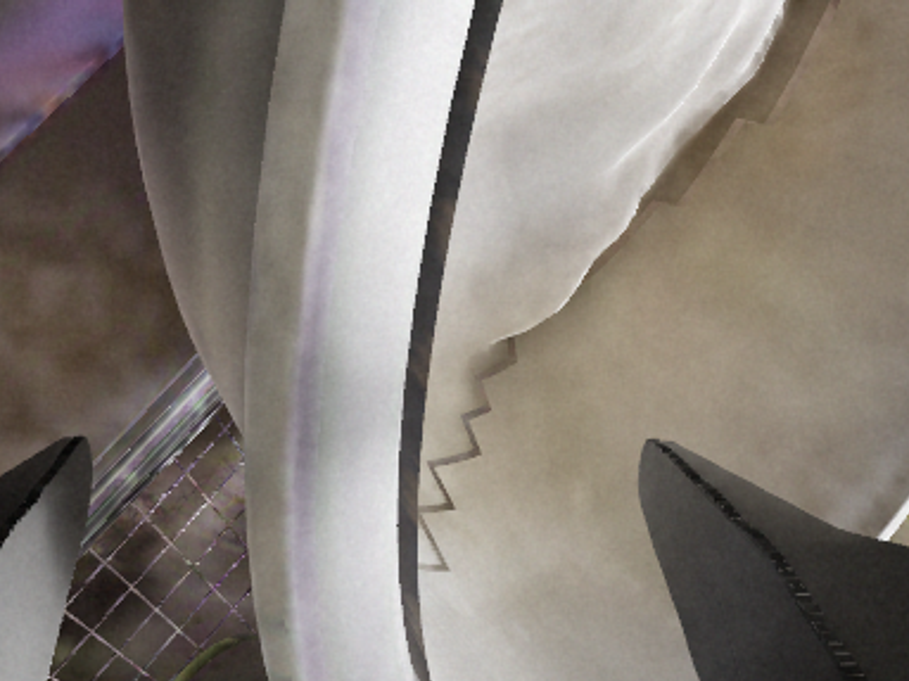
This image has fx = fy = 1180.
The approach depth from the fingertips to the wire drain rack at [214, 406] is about 16.2 cm.
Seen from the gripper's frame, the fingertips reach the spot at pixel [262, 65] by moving 1.1 cm to the left, 3.8 cm up and 1.4 cm forward.
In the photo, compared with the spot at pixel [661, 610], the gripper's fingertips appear higher.
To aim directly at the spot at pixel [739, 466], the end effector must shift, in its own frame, down.
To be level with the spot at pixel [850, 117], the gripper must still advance 25.2 cm.
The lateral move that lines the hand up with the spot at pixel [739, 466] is 11.4 cm to the right.
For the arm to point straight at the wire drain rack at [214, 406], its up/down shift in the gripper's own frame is 6.9 cm down.
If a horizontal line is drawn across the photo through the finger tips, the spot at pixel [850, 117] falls above it.
